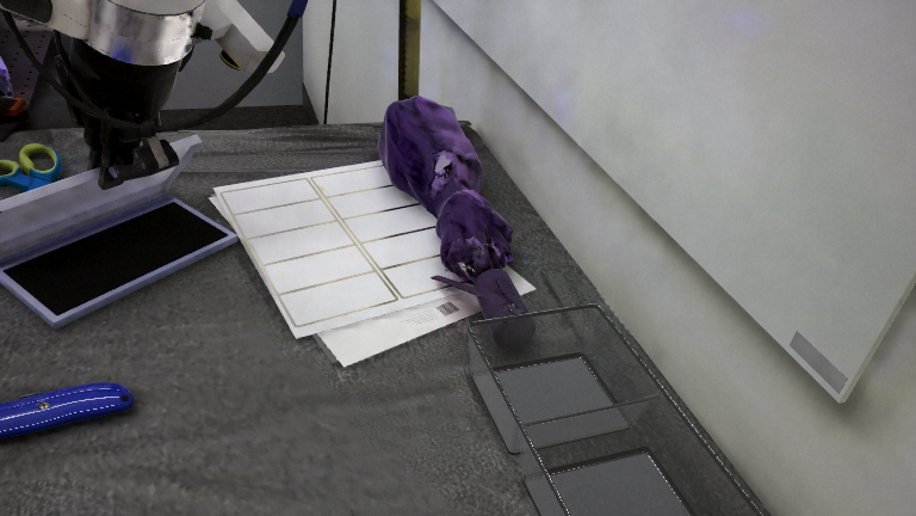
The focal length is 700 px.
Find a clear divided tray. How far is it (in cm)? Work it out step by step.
Pixel: (588, 392)
Edges: (526, 489), (660, 384)
Size in pixels = √((660 − 526)² + (489 − 384)²) = 170 px
True size ≈ 13.2 cm
Distance from the camera = focal length × true size / size in pixels = 700 × 13.2 / 170 = 54.4 cm
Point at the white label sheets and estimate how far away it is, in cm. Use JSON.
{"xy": [356, 240], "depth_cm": 74.5}
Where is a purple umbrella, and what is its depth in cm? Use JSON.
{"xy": [422, 155], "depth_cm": 81.0}
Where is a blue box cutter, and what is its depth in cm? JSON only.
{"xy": [12, 418], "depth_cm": 50.2}
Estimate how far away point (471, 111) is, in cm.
101.5
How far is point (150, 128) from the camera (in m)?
0.51
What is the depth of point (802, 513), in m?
0.49
